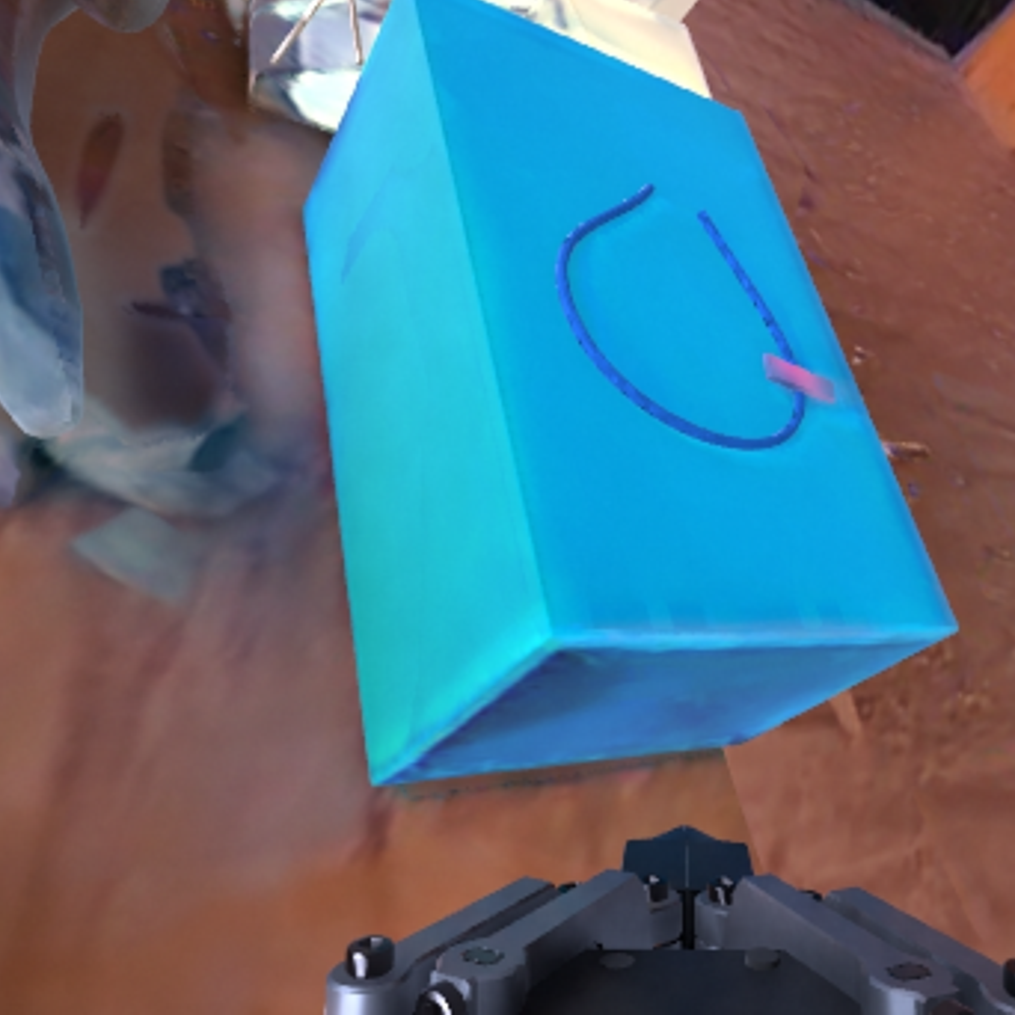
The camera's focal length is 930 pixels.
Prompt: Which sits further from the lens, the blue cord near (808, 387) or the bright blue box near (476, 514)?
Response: The blue cord.

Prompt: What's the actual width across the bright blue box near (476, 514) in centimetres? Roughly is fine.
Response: Around 26 cm across.

